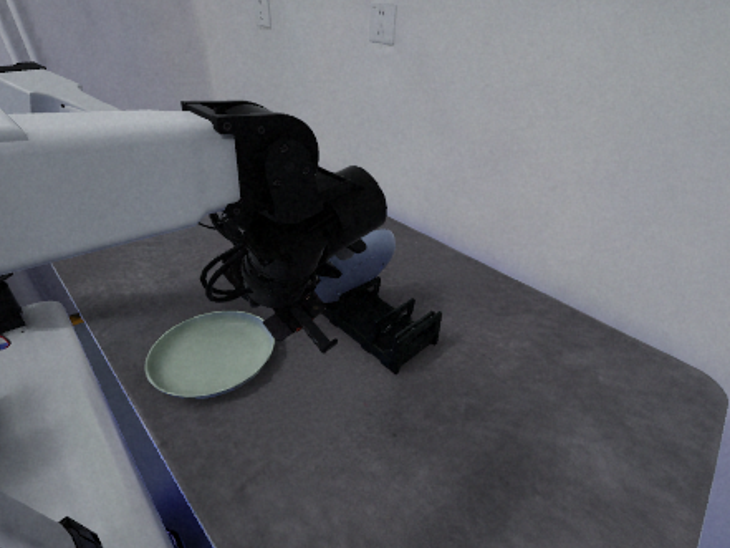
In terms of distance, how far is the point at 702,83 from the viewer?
52.7cm

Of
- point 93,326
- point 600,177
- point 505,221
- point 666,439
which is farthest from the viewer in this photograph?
point 505,221

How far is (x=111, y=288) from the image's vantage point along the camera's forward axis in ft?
2.774

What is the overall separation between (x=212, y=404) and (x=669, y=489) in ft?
2.211

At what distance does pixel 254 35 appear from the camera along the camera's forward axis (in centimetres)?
136.0

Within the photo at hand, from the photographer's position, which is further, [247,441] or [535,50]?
[535,50]

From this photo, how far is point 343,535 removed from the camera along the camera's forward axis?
0.451m

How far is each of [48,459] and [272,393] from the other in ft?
0.913

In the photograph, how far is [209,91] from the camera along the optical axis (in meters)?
1.769

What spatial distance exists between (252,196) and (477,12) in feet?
2.513

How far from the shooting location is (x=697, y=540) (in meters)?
0.427

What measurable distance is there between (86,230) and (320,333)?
0.711ft

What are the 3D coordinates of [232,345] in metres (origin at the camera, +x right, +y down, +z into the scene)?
(-0.229, 0.128, 0.707)

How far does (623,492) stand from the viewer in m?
0.477

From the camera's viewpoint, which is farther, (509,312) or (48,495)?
(509,312)

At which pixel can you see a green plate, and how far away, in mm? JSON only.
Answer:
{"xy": [217, 363], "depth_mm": 672}

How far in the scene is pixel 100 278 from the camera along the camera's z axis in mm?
874

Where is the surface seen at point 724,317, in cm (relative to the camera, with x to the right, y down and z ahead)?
(65.5, 7.9, 60.9)

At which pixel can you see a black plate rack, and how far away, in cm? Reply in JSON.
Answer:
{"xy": [368, 318], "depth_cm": 76.0}
